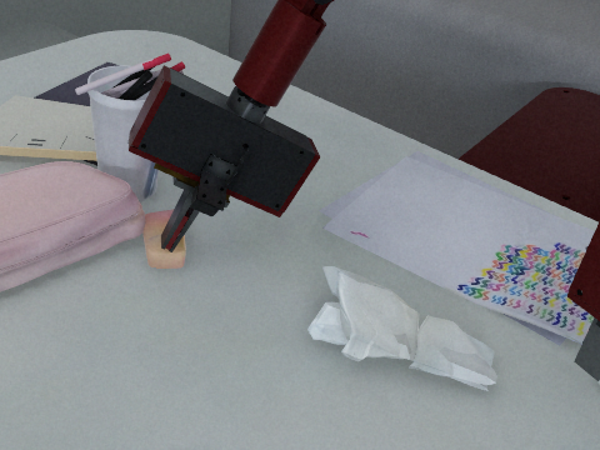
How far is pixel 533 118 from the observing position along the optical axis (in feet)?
4.194

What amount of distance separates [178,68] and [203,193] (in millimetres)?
188

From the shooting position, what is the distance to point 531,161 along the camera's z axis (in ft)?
3.764

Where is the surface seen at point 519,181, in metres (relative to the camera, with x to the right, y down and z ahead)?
(0.339, -0.067, 1.092)

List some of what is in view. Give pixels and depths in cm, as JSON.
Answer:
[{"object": "cream book", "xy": [50, 129], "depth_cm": 84.6}, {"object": "crumpled white tissue", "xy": [391, 320], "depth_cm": 60.1}, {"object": "paper sheets", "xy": [395, 220], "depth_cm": 80.5}]

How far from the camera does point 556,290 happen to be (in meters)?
0.728

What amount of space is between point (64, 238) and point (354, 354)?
0.975 feet

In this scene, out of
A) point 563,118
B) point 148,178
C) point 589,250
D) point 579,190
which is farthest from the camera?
point 563,118

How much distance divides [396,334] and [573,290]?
146 mm

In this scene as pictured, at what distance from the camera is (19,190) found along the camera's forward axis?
2.222 ft

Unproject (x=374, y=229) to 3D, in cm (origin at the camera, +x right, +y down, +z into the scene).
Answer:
(8.4, 0.5, 78.7)

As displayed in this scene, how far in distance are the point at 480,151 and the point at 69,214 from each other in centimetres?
72.8

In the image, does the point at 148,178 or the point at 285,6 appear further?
the point at 148,178

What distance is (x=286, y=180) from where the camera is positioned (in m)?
0.652

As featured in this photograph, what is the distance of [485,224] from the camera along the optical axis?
81.9 centimetres

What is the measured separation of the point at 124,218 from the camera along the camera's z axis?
695 mm

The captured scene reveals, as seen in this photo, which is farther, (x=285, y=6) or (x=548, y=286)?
(x=548, y=286)

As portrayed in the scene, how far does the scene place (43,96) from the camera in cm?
94.0
